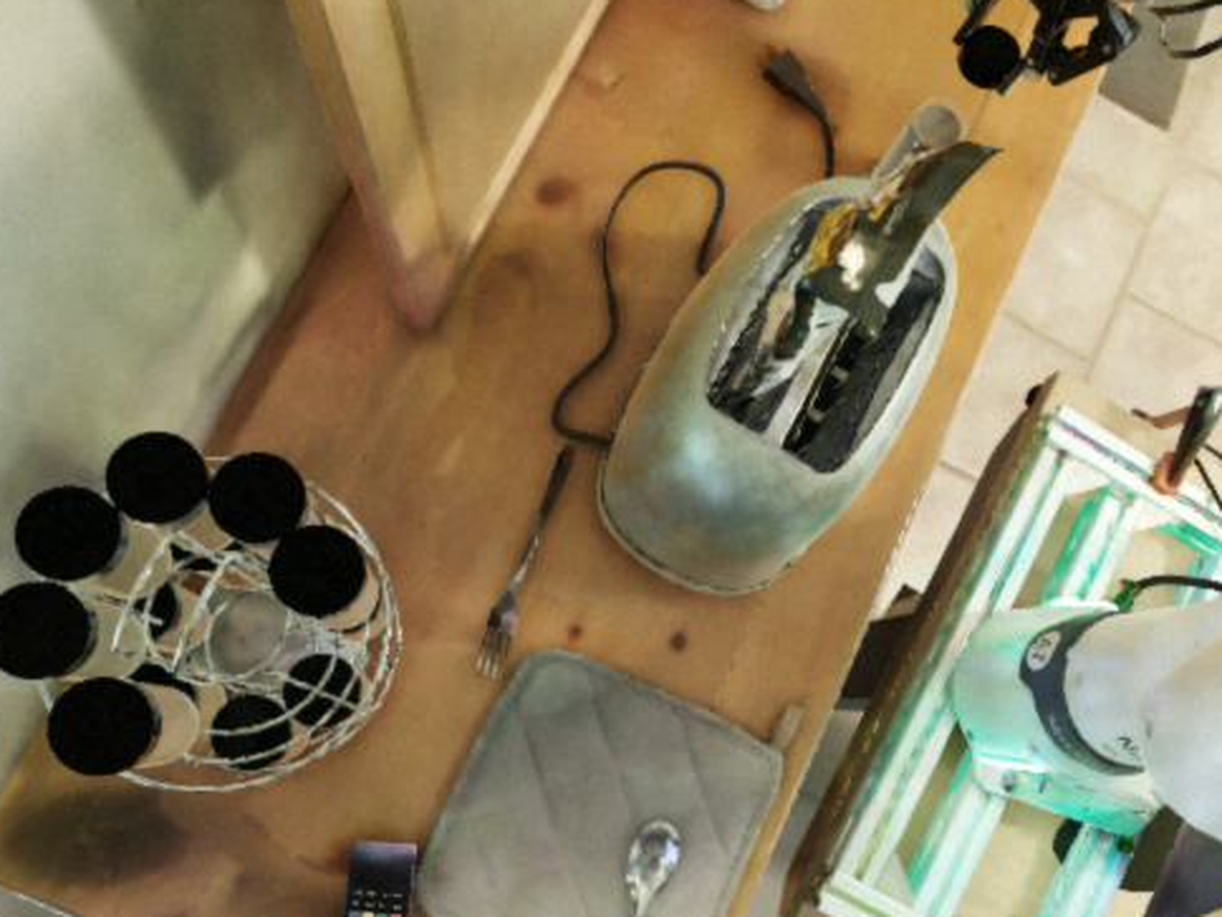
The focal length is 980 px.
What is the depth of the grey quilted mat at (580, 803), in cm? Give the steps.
Physical span: about 21.5 cm
Opposite edges: (469, 756), (744, 874)
Span in the image = sqrt((744 - 469)^2 + (874 - 756)^2) = 299 px
Distance from the camera = focal length * physical span / span in the image = 980 * 21.5 / 299 = 70.5 cm
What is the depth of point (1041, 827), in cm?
89.8
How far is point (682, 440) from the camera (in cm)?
56.6
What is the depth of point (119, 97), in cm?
42.8
